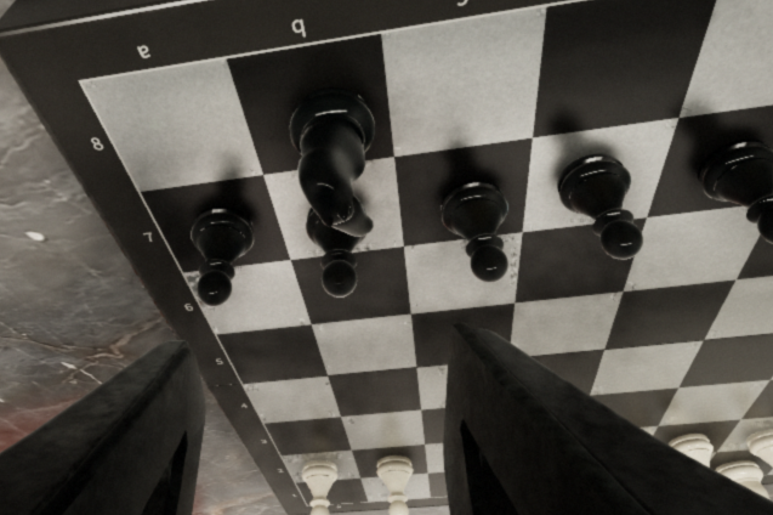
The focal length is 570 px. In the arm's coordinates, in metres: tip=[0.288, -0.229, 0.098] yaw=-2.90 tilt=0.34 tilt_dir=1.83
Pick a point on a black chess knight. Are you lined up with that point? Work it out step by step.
Black chess knight: pixel (339, 140)
Where the gripper would land: (321, 217)
Error right in the picture ≈ 0.004 m
Error up in the picture ≈ 0.006 m
Picture right, in the arm's axes = (cos(yaw), sin(yaw)) = (cos(-2.90), sin(-2.90)) = (-0.971, -0.239)
Picture up, in the arm's axes = (-sin(yaw), cos(yaw)) = (0.239, -0.971)
Move = error right * picture right + error up * picture up = 0.004 * (-0.971, -0.239) + 0.006 * (0.239, -0.971) = (-0.002, -0.007) m
Goal = tip + move = (0.288, -0.229) + (-0.002, -0.007) = (0.286, -0.236) m
Length of the move = sqrt((-0.002)^2 + (-0.007)^2) = 0.007 m
Lined up (within 0.02 m)? 0.007 < 0.02, so yes
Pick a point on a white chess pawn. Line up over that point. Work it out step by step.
White chess pawn: pixel (768, 445)
Where the gripper would land: (321, 217)
Error right in the picture ≈ 0.184 m
Error up in the picture ≈ -0.158 m
Picture right, in the arm's axes = (cos(yaw), sin(yaw)) = (cos(-2.90), sin(-2.90)) = (-0.971, -0.239)
Picture up, in the arm's axes = (-sin(yaw), cos(yaw)) = (0.239, -0.971)
Move = error right * picture right + error up * picture up = 0.184 * (-0.971, -0.239) + (-0.158) * (0.239, -0.971) = (-0.216, 0.109) m
Goal = tip + move = (0.288, -0.229) + (-0.216, 0.109) = (0.072, -0.120) m
Length of the move = sqrt((-0.216)^2 + 0.109^2) = 0.242 m
Already lined up (within 0.02 m)? 0.242 >= 0.02, so no
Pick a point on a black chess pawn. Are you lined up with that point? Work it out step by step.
Black chess pawn: pixel (752, 170)
Where the gripper would land: (321, 217)
Error right in the picture ≈ 0.096 m
Error up in the picture ≈ -0.008 m (measured parallel to the ground, though from here the point appears above the landing spot)
Picture right, in the arm's axes = (cos(yaw), sin(yaw)) = (cos(-2.90), sin(-2.90)) = (-0.971, -0.239)
Picture up, in the arm's axes = (-sin(yaw), cos(yaw)) = (0.239, -0.971)
Move = error right * picture right + error up * picture up = 0.096 * (-0.971, -0.239) + (-0.008) * (0.239, -0.971) = (-0.095, -0.015) m
Goal = tip + move = (0.288, -0.229) + (-0.095, -0.015) = (0.193, -0.244) m
Length of the move = sqrt((-0.095)^2 + (-0.015)^2) = 0.096 m
Lined up (within 0.02 m)? 0.096 >= 0.02, so no
